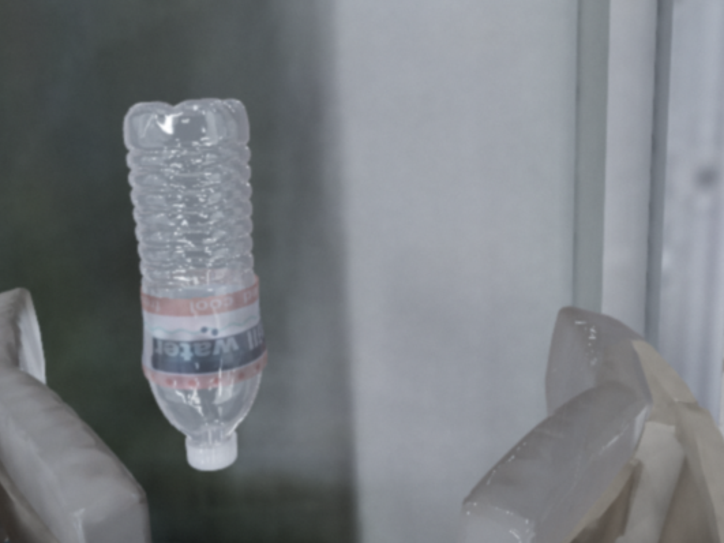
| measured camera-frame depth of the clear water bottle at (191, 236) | 32 centimetres |
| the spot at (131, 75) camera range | 37 centimetres |
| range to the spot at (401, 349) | 38 centimetres |
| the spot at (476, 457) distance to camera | 39 centimetres |
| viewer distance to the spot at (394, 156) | 35 centimetres |
